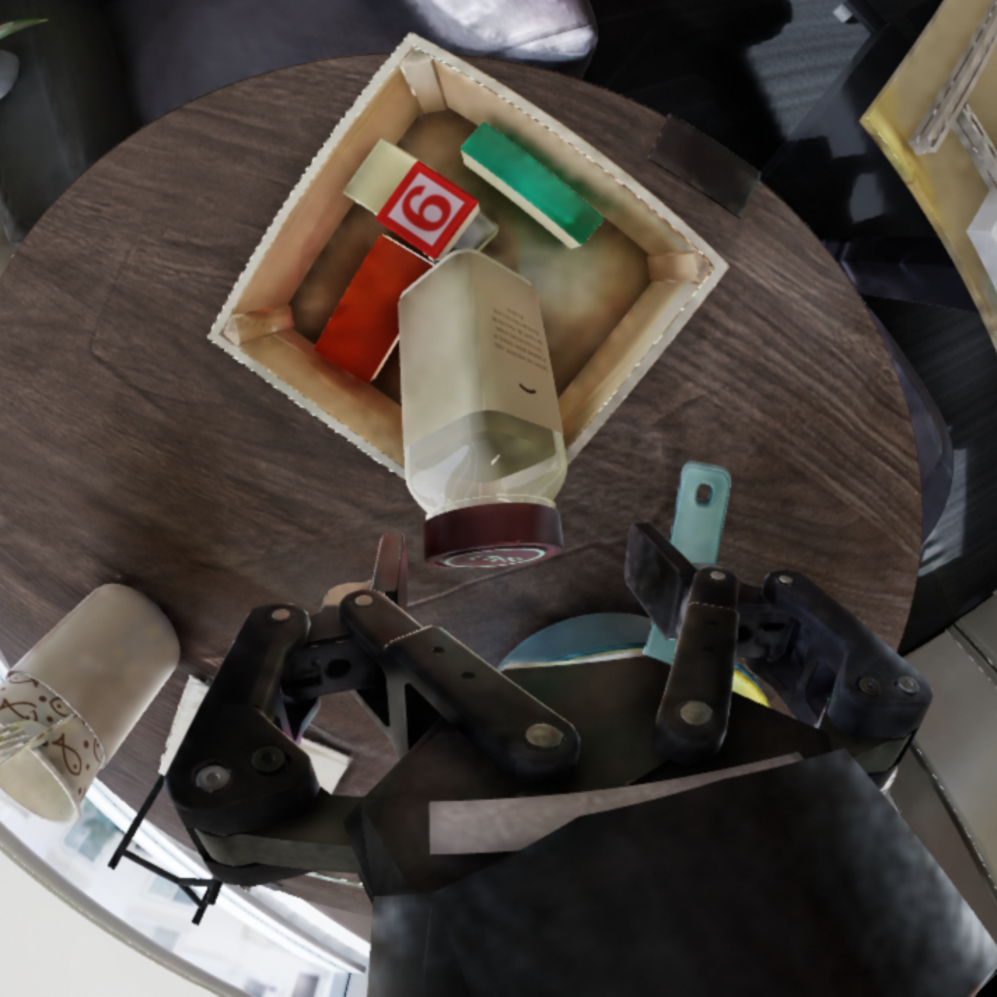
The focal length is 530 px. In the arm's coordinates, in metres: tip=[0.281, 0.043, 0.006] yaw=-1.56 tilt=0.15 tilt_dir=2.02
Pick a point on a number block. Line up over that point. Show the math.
Number block: at (437, 220)
Spot straight below the gripper: (513, 534)
Offset right in the picture ~ -0.025 m
Offset up in the picture ~ 0.104 m
Picture right, in the arm's axes = (cos(yaw), sin(yaw)) = (cos(-1.56), sin(-1.56)) = (0.011, -1.000)
Picture up, in the arm's axes = (-sin(yaw), cos(yaw)) = (1.000, 0.011)
Move = offset right * picture right + offset up * picture up = -0.025 * (0.011, -1.000) + 0.104 * (1.000, 0.011) = (0.104, 0.026) m
New position = tip + move = (0.281, 0.043) + (0.104, 0.026) = (0.385, 0.069) m
Distance to move = sqrt(0.104**2 + 0.026**2) = 0.107 m
Lined up before moving (within 0.02 m)? 0.107 >= 0.02, so no
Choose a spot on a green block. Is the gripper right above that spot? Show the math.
Green block: at (573, 220)
Spot straight below the gripper: (513, 534)
Offset right in the picture ~ 0.022 m
Offset up in the picture ~ 0.107 m
Picture right, in the arm's axes = (cos(yaw), sin(yaw)) = (cos(-1.56), sin(-1.56)) = (0.011, -1.000)
Picture up, in the arm's axes = (-sin(yaw), cos(yaw)) = (1.000, 0.011)
Move = offset right * picture right + offset up * picture up = 0.022 * (0.011, -1.000) + 0.107 * (1.000, 0.011) = (0.107, -0.021) m
New position = tip + move = (0.281, 0.043) + (0.107, -0.021) = (0.388, 0.022) m
Distance to move = sqrt(0.107**2 + (-0.021)**2) = 0.109 m
Lined up (within 0.02 m)? 0.109 >= 0.02, so no
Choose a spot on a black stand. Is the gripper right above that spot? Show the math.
Black stand: at (209, 896)
Spot straight below the gripper: (513, 534)
Offset right in the picture ~ -0.198 m
Offset up in the picture ~ -0.310 m
Picture right, in the arm's axes = (cos(yaw), sin(yaw)) = (cos(-1.56), sin(-1.56)) = (0.011, -1.000)
Picture up, in the arm's axes = (-sin(yaw), cos(yaw)) = (1.000, 0.011)
Move = offset right * picture right + offset up * picture up = -0.198 * (0.011, -1.000) + (-0.310) * (1.000, 0.011) = (-0.312, 0.195) m
New position = tip + move = (0.281, 0.043) + (-0.312, 0.195) = (-0.031, 0.238) m
Distance to move = sqrt((-0.312)**2 + 0.195**2) = 0.368 m
Lined up (within 0.02 m)? 0.368 >= 0.02, so no
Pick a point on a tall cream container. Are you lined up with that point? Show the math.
Tall cream container: at (114, 650)
Spot straight below the gripper: (513, 534)
Offset right in the picture ~ -0.217 m
Offset up in the picture ~ -0.101 m
Picture right, in the arm's axes = (cos(yaw), sin(yaw)) = (cos(-1.56), sin(-1.56)) = (0.011, -1.000)
Picture up, in the arm's axes = (-sin(yaw), cos(yaw)) = (1.000, 0.011)
Move = offset right * picture right + offset up * picture up = -0.217 * (0.011, -1.000) + (-0.101) * (1.000, 0.011) = (-0.103, 0.216) m
New position = tip + move = (0.281, 0.043) + (-0.103, 0.216) = (0.178, 0.259) m
Distance to move = sqrt((-0.103)**2 + 0.216**2) = 0.239 m
Lined up (within 0.02 m)? 0.239 >= 0.02, so no
